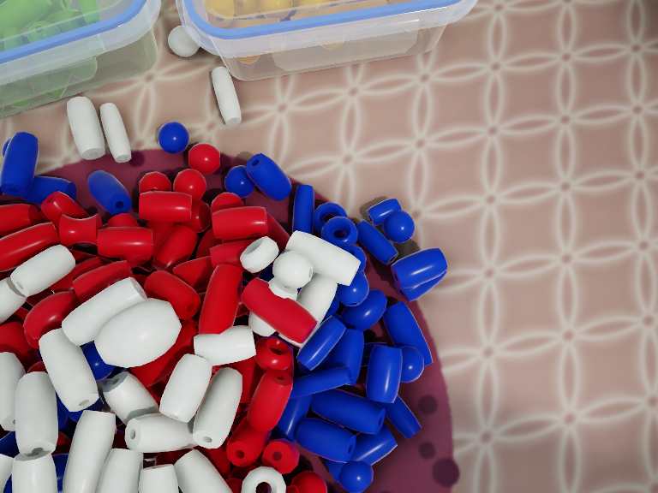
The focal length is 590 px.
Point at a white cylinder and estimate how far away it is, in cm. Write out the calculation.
Location: (230, 98)
Edges: (218, 66), (234, 124)
Apparent span = √((234 − 218)² + (124 − 66)²) = 60 px
Actual span ≈ 3.3 cm
Distance = focal length × actual span ÷ apparent span = 590 × 3.3 ÷ 60 = 32.5 cm
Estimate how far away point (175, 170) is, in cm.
31.0
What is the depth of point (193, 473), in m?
0.225
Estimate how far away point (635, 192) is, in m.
0.306
